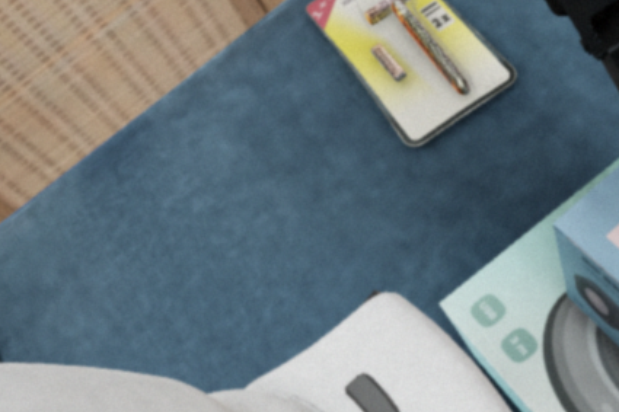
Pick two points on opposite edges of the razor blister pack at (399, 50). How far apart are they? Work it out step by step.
Real size ~ 9.9 cm
Endpoints: (360, 81), (455, 9)
Apparent size = sqrt((455 - 360)**2 + (81 - 9)**2) = 119 px
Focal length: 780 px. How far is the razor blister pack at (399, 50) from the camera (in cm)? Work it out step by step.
Depth = focal length * real size / apparent size = 780 * 9.9 / 119 = 64.9 cm
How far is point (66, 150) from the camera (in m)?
1.147
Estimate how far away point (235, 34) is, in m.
1.160
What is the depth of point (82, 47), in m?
1.041
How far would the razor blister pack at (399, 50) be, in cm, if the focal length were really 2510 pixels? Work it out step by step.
Depth = focal length * real size / apparent size = 2510 * 9.9 / 119 = 208.8 cm
